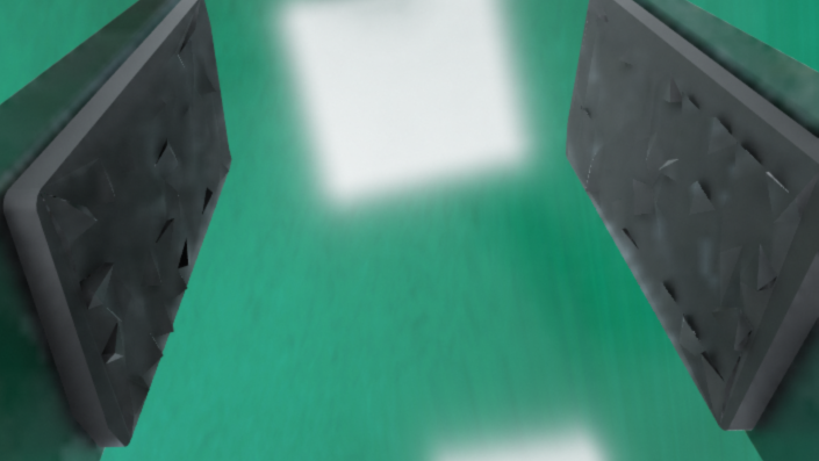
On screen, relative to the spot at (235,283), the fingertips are higher.
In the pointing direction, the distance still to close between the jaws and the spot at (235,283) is 59 mm.
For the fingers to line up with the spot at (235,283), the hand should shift 42 mm to the left.
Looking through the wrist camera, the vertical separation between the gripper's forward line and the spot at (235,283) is 88 mm down.
